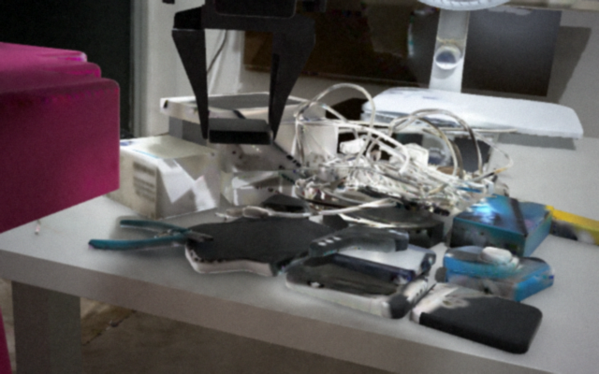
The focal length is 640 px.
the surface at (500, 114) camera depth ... 1088 millimetres
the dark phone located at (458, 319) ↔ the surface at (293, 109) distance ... 297 millimetres
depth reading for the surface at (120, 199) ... 605 millimetres
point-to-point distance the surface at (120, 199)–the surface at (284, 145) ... 167 millimetres
